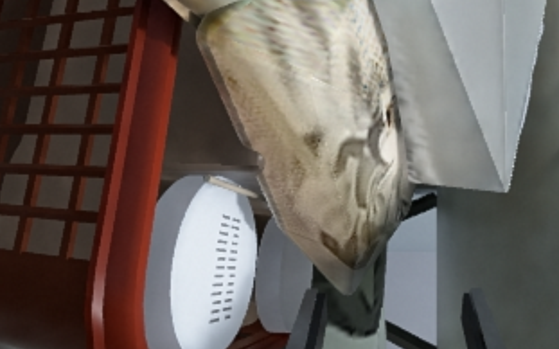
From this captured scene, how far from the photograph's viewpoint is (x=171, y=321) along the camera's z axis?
4.25 inches

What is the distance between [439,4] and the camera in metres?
0.105

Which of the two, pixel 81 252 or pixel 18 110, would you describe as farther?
pixel 18 110

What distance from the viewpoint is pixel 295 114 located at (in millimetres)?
110

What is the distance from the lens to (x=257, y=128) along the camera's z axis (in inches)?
4.45

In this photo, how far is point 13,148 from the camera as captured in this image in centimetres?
13.0

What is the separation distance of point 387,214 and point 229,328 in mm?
65

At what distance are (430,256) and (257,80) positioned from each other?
1.752 meters

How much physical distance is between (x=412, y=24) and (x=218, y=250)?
84mm

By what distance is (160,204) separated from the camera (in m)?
0.117

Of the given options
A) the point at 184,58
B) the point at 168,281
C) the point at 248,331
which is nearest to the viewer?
the point at 168,281

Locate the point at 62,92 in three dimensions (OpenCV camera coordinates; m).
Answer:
(-0.050, -0.020, 0.120)

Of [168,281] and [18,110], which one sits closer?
[168,281]

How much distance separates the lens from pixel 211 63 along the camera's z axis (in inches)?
4.04

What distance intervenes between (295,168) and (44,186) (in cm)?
6.1

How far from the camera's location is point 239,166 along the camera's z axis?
0.392 ft

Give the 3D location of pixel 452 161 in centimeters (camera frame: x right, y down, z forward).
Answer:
(6.0, -0.5, 13.6)

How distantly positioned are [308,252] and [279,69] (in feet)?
0.234

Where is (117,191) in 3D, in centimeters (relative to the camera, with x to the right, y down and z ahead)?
(-3.1, 0.4, 9.9)

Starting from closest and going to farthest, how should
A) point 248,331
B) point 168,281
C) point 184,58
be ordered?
point 168,281 → point 184,58 → point 248,331

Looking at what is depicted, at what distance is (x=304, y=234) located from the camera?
0.457 feet

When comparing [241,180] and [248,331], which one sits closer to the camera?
[241,180]
